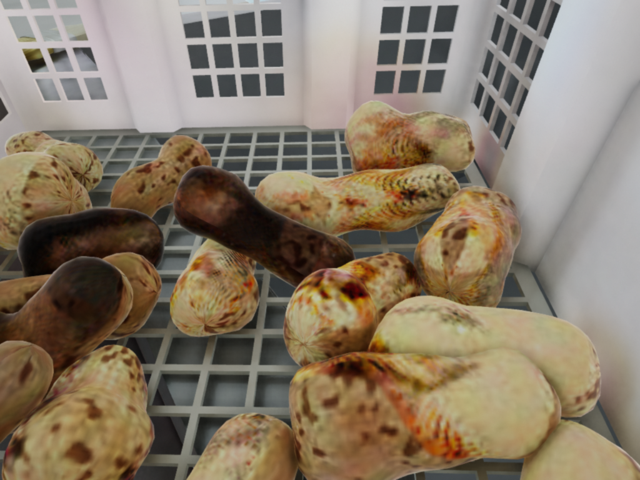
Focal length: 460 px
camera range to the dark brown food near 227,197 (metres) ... 0.162
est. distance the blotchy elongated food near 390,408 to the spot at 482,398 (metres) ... 0.023
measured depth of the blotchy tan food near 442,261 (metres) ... 0.157
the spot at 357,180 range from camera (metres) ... 0.196
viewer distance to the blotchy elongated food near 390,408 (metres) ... 0.109
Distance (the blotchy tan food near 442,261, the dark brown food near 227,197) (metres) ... 0.078
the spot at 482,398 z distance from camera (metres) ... 0.111
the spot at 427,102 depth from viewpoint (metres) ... 0.297
